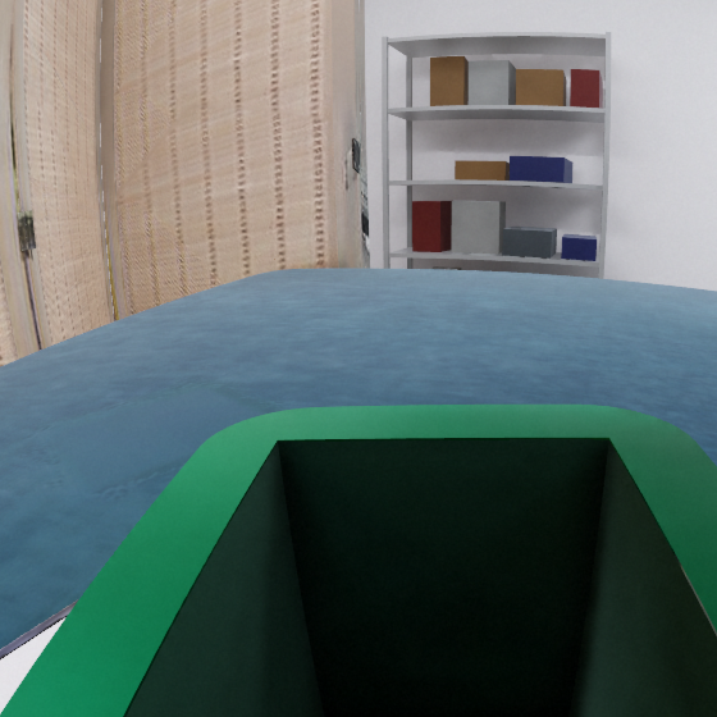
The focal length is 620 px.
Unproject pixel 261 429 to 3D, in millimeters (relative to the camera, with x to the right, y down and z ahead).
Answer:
(-14, 10, 87)

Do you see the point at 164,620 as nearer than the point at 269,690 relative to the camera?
Yes

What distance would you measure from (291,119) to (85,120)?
0.37 m

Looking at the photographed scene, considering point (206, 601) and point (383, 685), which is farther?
point (383, 685)

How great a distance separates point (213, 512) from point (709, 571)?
5.1 centimetres

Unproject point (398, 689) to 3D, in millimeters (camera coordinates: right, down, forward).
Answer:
(6, 55, 93)

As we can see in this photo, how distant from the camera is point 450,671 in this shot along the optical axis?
90 millimetres

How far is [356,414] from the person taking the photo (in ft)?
0.29

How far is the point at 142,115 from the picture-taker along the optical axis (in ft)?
3.24

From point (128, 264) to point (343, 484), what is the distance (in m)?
1.10

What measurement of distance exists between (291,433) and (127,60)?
3.712 feet

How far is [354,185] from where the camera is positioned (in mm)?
845

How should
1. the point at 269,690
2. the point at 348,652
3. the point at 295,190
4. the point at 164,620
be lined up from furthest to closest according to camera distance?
1. the point at 295,190
2. the point at 348,652
3. the point at 269,690
4. the point at 164,620

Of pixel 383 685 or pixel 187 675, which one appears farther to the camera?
pixel 383 685

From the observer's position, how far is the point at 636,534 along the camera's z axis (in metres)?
0.06

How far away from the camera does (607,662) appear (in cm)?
6.9

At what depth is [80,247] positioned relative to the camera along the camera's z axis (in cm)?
88.0

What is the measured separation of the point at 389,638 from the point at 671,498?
5.2 cm

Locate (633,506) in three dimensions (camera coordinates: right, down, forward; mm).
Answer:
(31, 16, 64)

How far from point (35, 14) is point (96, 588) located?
83.0cm

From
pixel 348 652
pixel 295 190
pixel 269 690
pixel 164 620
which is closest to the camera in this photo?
pixel 164 620

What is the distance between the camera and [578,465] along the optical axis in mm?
78

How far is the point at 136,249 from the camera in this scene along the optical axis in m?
1.06
